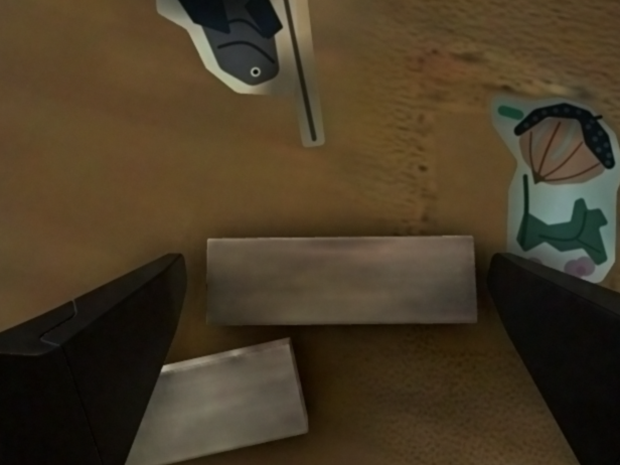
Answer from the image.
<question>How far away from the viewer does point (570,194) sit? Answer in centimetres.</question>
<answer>Maybe 13.2 cm.</answer>
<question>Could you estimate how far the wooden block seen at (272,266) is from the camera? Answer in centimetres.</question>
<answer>I'd say 11.2 cm.</answer>
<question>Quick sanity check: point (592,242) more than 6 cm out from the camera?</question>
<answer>Yes</answer>
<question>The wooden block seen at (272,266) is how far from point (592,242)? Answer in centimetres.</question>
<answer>approx 10.2 cm</answer>
